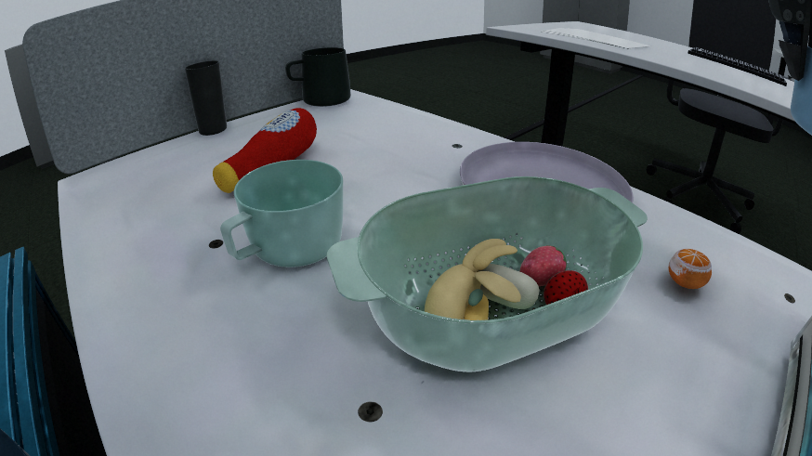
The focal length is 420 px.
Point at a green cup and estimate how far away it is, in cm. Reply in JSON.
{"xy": [289, 220], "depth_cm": 42.1}
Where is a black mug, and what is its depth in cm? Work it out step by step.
Location: (318, 72)
Endpoints: (296, 80), (348, 74)
Span in pixels = sqrt((348 - 296)**2 + (80 - 74)**2) = 52 px
True span ~ 12.4 cm
Distance from the camera = focal length * true span / span in pixels = 420 * 12.4 / 52 = 100.2 cm
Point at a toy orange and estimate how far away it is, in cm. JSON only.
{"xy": [685, 265], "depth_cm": 37.5}
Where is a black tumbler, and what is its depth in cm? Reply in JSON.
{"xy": [215, 119], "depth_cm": 83.7}
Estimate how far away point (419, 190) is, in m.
0.610
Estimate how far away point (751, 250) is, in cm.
42.8
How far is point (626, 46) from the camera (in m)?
0.964
